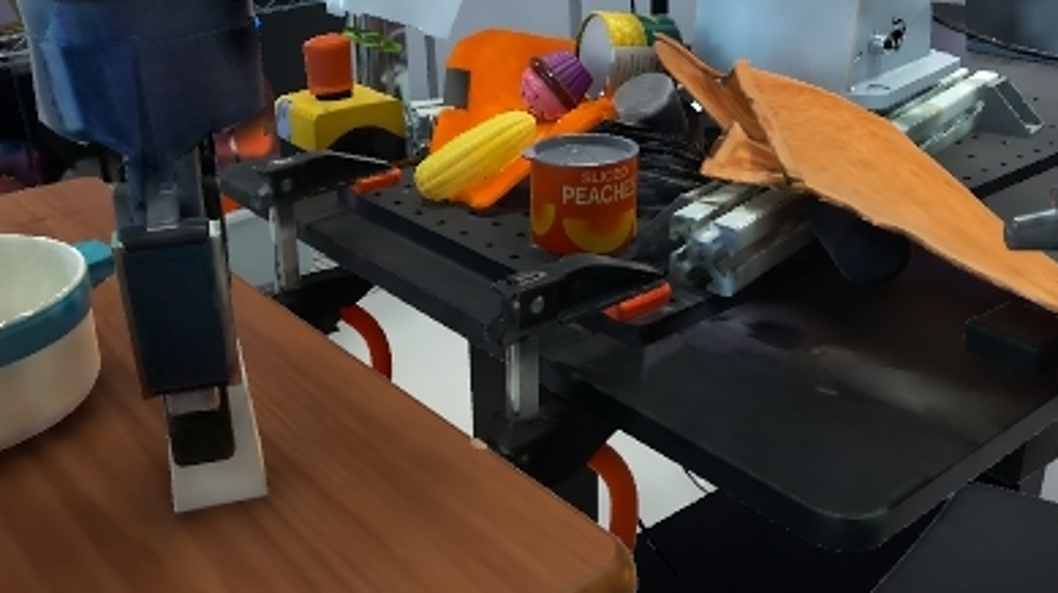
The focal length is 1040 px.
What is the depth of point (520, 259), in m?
0.609
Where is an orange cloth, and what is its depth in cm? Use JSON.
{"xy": [904, 178], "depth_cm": 53.6}
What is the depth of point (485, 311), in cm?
57.4
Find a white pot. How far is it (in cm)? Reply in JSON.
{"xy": [4, 363], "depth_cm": 42.9}
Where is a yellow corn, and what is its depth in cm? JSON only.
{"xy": [461, 170], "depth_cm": 68.7}
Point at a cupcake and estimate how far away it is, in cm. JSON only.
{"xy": [542, 93], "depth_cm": 72.1}
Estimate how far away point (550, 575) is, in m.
0.367
